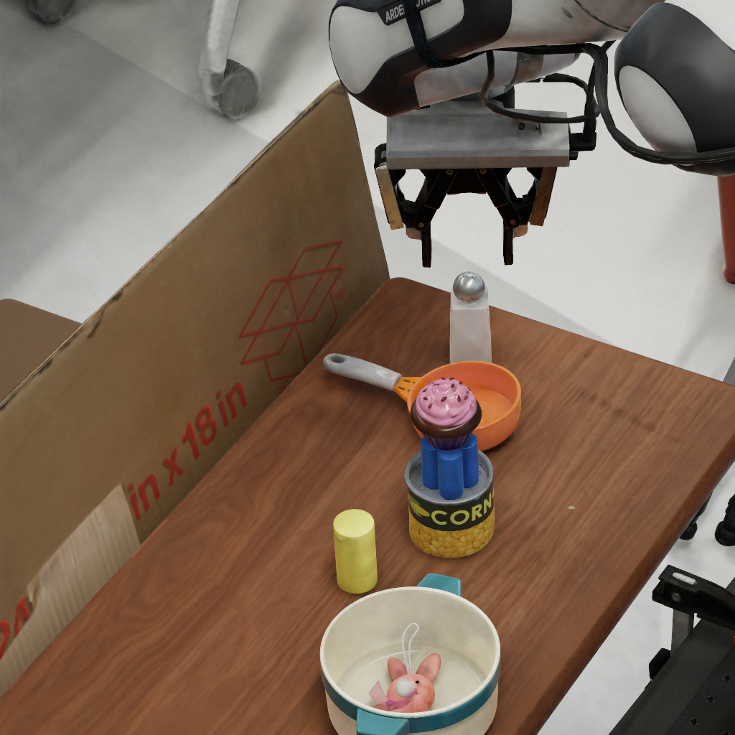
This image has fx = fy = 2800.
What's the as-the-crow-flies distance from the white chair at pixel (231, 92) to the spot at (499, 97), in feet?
Just about 5.9 feet.
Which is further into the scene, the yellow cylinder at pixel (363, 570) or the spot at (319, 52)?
The more distant is the spot at (319, 52).
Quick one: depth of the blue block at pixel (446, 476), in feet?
About 6.7 feet from the camera.
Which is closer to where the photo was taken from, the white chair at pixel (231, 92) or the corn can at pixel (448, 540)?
The corn can.
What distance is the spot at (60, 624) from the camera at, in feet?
About 6.9 feet.
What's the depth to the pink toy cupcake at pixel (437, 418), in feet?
Close to 6.6 feet.
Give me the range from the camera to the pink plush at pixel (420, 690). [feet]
6.4 feet.
